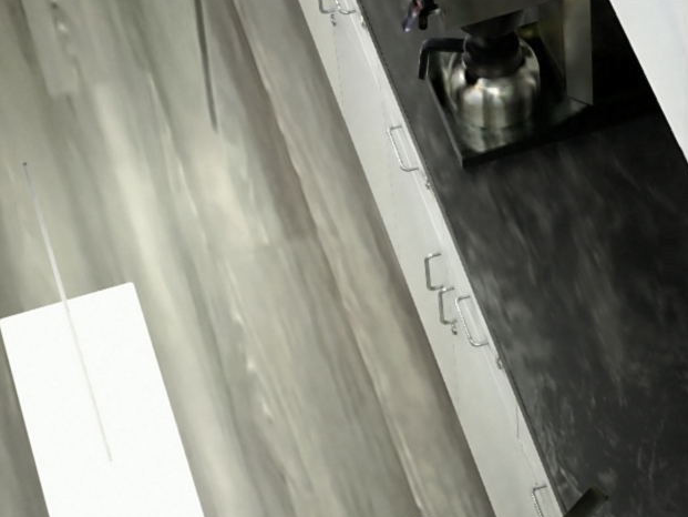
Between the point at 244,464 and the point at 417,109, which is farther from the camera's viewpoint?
the point at 244,464

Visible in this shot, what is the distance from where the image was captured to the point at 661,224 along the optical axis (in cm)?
440.2

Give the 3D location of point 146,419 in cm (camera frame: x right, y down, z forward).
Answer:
(-19.0, 15.5, 252.8)

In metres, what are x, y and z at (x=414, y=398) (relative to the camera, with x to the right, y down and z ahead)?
(0.143, 0.282, 5.279)

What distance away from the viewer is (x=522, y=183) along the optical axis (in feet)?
14.687

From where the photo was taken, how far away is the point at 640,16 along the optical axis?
3931 millimetres

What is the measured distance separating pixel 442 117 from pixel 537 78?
7.35 inches

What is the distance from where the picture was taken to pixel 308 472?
5.198 m

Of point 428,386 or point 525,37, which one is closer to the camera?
point 525,37

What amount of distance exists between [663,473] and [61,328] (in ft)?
5.668

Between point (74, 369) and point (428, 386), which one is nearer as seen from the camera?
point (74, 369)

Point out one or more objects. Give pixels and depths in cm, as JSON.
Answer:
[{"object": "steel coffee carafe", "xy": [478, 69], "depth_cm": 443.7}, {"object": "wall cupboard door", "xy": [643, 10], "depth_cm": 390.8}]

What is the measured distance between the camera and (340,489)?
16.956ft

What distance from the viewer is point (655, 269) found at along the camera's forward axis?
14.269 feet

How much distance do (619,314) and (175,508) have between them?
6.361 feet

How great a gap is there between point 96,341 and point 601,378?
1773 millimetres

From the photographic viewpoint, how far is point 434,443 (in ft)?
17.106

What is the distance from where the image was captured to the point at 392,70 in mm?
4648
